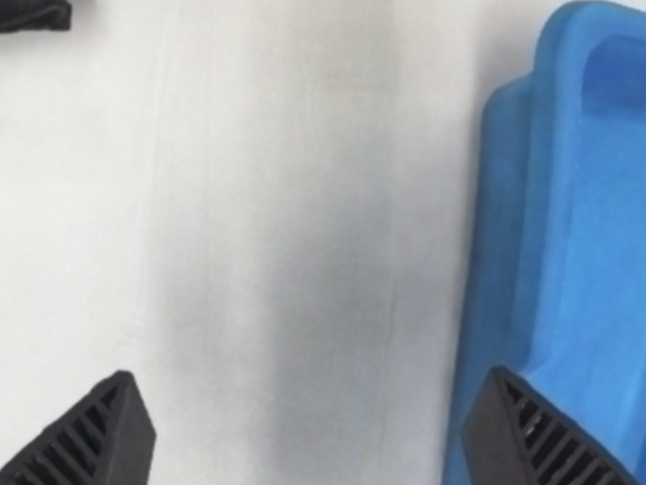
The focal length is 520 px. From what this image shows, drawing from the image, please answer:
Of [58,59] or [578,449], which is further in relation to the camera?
[58,59]

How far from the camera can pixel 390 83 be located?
0.659 feet

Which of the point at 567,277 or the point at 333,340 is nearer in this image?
the point at 333,340

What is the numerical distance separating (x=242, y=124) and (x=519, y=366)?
127 mm

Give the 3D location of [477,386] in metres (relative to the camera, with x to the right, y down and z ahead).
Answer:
(0.064, 0.060, 0.204)

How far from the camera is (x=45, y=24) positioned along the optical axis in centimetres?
12.8

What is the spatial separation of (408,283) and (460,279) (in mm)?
27

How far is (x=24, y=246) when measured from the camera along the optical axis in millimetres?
168

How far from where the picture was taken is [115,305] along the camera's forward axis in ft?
0.600

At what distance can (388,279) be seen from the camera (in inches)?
8.54

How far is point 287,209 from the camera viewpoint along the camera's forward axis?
0.197 meters

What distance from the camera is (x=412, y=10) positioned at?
0.649ft

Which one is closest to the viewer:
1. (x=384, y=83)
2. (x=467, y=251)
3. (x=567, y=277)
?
(x=384, y=83)

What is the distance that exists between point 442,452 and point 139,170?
0.198 meters

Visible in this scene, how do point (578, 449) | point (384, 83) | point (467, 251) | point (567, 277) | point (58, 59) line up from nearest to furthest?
1. point (578, 449)
2. point (58, 59)
3. point (384, 83)
4. point (467, 251)
5. point (567, 277)

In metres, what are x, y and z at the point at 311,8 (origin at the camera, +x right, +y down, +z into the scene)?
(-0.004, -0.090, 0.185)

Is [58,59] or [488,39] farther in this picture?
[488,39]

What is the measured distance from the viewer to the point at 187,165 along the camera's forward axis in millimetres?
182

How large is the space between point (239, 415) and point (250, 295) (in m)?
0.053

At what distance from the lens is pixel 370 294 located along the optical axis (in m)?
0.215

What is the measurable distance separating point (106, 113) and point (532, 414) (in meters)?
0.161

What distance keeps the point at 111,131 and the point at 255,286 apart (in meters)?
0.080

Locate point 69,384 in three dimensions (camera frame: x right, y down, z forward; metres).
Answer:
(-0.099, 0.057, 0.182)
